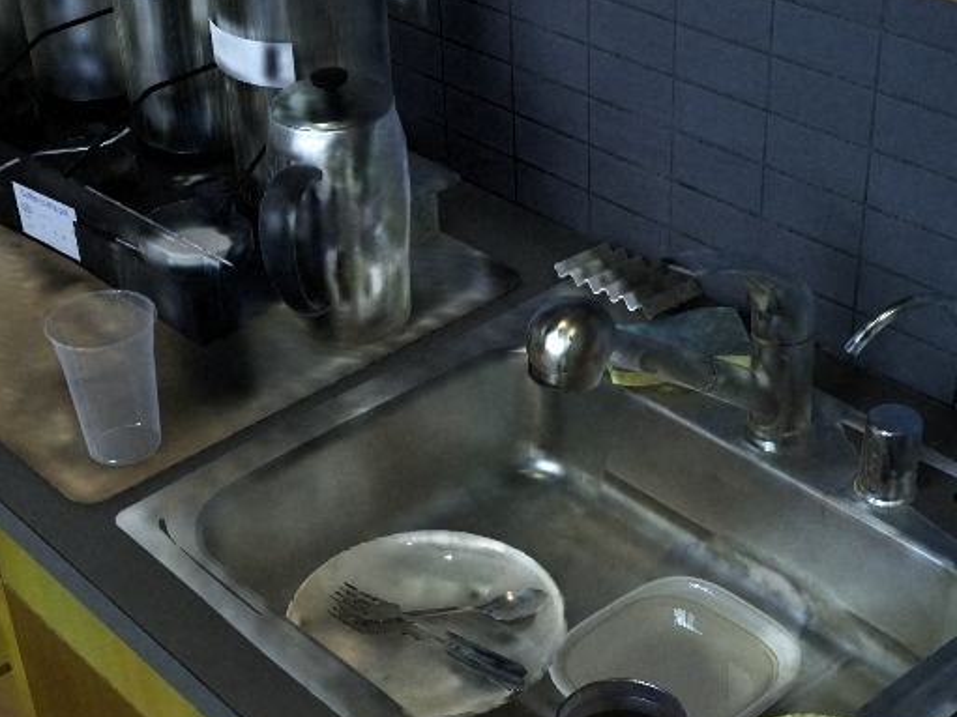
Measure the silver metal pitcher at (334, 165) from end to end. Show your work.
Physical size ≈ 23.7 cm
Opposite edges: (334, 67), (334, 345)
Size in pixels = 345 - 67 = 278 px
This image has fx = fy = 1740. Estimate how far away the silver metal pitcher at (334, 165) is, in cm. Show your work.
Distance = focal length * physical size / size in pixels = 1740 * 23.7 / 278 = 148.3 cm
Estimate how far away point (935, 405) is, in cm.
136.4
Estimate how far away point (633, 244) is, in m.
1.573
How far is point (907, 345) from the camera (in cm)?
136.5
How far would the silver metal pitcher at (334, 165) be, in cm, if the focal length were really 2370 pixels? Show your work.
Distance = focal length * physical size / size in pixels = 2370 * 23.7 / 278 = 202.0 cm
